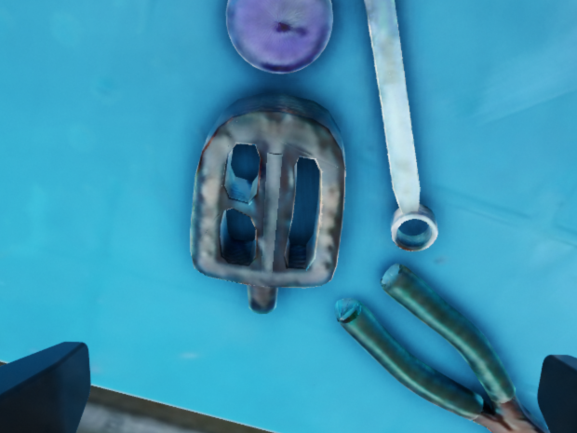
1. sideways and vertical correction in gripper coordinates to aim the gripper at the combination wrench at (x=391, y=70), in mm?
35 to the right and 58 up
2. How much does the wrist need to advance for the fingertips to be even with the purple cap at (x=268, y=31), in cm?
12.3
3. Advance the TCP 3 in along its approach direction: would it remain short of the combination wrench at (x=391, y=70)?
Yes.
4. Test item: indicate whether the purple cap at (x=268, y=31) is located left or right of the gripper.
left
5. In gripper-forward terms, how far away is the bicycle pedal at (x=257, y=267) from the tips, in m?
0.144
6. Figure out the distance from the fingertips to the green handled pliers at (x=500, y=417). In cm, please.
24.8
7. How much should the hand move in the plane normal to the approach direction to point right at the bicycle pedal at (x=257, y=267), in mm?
17 to the left and 26 down
